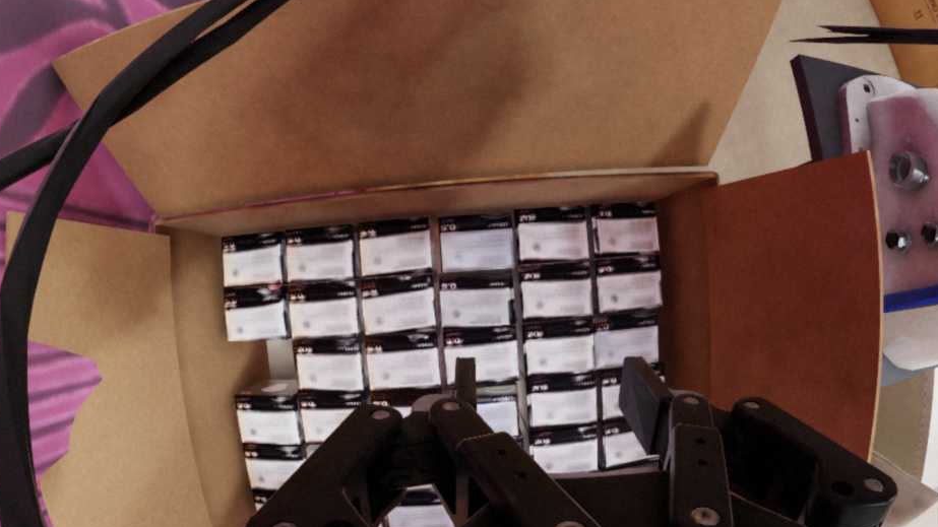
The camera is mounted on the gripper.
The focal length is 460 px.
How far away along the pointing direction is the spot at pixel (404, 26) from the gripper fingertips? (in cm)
1.7 centimeters
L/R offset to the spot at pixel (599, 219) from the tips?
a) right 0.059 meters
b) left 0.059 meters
a
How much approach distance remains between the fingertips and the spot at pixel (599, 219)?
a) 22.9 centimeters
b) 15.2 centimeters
b
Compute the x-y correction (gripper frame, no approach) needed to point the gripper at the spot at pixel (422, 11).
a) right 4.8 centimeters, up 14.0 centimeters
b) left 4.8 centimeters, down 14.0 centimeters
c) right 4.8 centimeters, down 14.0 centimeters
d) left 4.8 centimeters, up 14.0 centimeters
d
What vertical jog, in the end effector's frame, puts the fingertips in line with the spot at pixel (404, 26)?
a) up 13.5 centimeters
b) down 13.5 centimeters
a
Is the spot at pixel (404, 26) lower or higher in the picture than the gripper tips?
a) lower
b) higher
b
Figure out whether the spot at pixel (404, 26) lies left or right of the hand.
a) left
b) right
a
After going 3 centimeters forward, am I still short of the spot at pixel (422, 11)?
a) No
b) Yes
a
